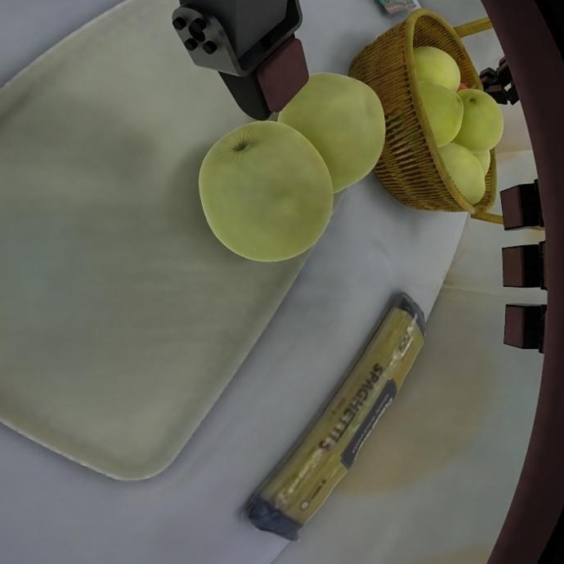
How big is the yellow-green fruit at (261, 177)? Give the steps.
Actual size ≈ 7.4 cm
Opposite edges: (244, 125), (288, 258)
Apparent size = √((288 - 244)² + (258 - 125)²) = 140 px
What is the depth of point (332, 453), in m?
0.253
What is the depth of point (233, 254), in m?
0.220
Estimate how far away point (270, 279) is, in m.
0.236
